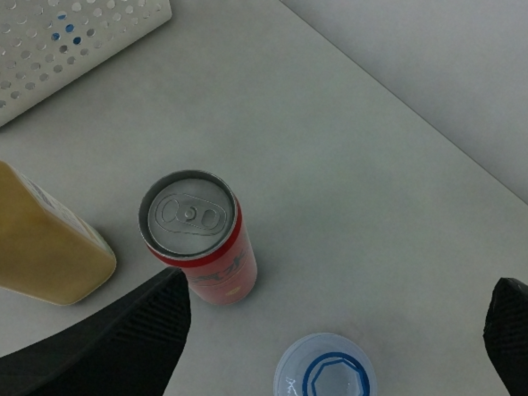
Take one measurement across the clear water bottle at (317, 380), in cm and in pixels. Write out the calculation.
Real size ~ 6.2 cm
Edges: (273, 380), (376, 380)
Apparent size = 376 - 273 = 103 px
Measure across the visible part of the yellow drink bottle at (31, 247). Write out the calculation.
Real size ~ 7.1 cm
Edges: (18, 293), (48, 194)
Apparent size = sqrt((48 - 18)**2 + (293 - 194)**2) = 103 px
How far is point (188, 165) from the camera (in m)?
0.399
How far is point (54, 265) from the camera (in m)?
0.281
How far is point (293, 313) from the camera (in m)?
0.352
